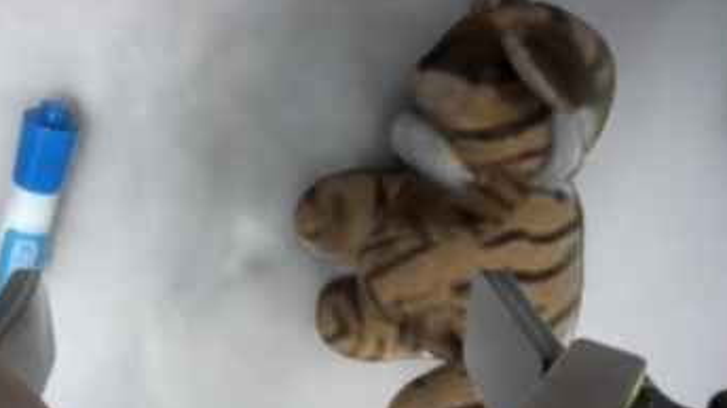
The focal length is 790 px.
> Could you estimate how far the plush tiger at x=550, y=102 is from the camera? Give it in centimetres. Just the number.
21
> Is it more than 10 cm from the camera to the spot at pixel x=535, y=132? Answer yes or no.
Yes
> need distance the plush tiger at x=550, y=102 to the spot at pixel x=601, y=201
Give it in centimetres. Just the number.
10
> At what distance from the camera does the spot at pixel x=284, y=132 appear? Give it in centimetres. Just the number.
27
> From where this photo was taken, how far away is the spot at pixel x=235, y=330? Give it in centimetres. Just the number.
30
